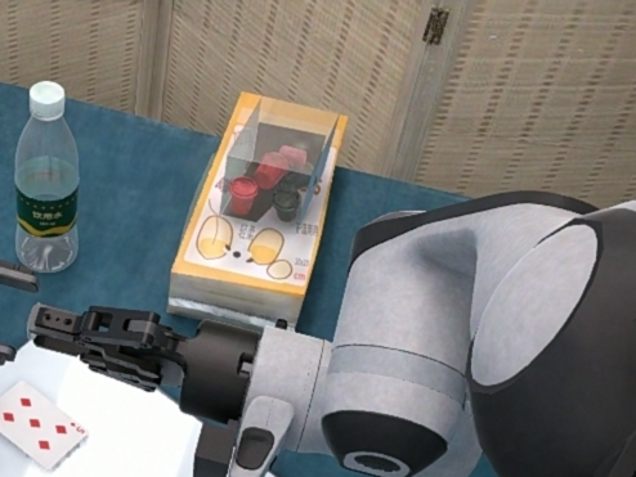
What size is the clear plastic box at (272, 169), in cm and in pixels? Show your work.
Physical size ≈ 12.9 cm
Opposite edges: (257, 225), (292, 101)
Size in pixels = sqrt((292 - 257)^2 + (225 - 101)^2) = 129 px
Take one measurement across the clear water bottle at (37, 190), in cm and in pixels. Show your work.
Physical size ≈ 6.0 cm
Opposite edges: (15, 190), (78, 190)
Size in pixels = 78 - 15 = 63 px
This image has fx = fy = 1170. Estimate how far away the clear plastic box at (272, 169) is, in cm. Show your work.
Distance = focal length * physical size / size in pixels = 1170 * 12.9 / 129 = 117.0 cm
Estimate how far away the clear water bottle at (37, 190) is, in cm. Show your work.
Distance = focal length * physical size / size in pixels = 1170 * 6.0 / 63 = 111.4 cm
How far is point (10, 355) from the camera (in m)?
0.888
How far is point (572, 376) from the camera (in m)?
0.369
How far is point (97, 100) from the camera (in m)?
1.935
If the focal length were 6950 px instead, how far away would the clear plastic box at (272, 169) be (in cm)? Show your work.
Distance = focal length * physical size / size in pixels = 6950 * 12.9 / 129 = 695.0 cm
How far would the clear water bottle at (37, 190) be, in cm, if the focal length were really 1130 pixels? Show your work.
Distance = focal length * physical size / size in pixels = 1130 * 6.0 / 63 = 107.6 cm
